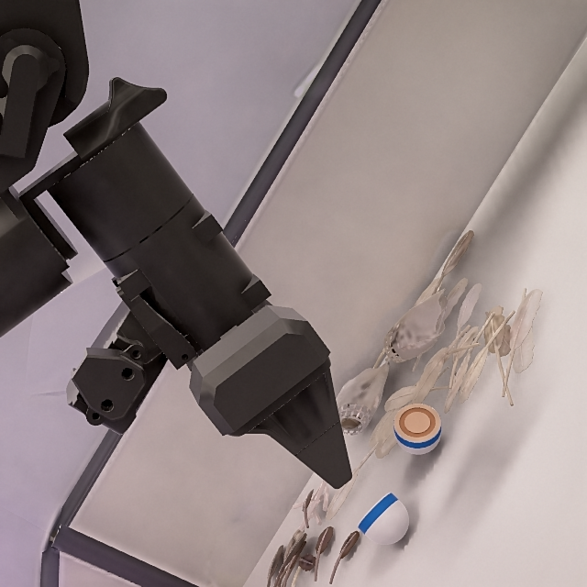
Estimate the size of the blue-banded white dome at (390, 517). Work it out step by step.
Physical span ≈ 2.6 cm
Opposite edges: (370, 539), (403, 505)
Apparent span = √((403 - 370)² + (539 - 505)²) = 47 px
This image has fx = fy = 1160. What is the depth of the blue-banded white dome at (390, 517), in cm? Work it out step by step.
Distance from the camera = focal length · physical span / apparent span = 1160 · 2.6 / 47 = 64.2 cm
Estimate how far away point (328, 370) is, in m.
0.55
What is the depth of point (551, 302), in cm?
62.4
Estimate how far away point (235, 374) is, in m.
0.51
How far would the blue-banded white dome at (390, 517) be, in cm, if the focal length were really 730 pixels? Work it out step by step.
Distance from the camera = focal length · physical span / apparent span = 730 · 2.6 / 47 = 40.4 cm
